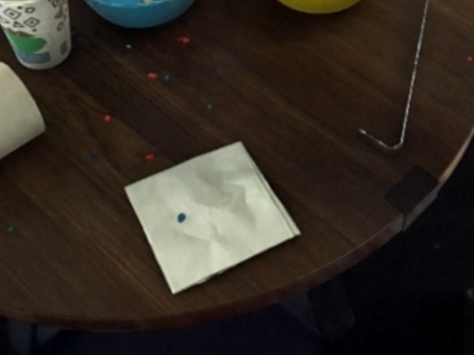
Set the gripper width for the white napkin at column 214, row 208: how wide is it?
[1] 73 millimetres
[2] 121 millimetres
[2]

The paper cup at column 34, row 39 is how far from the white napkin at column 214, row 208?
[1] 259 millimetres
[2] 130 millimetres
[1]

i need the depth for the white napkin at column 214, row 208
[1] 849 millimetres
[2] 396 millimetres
[1]

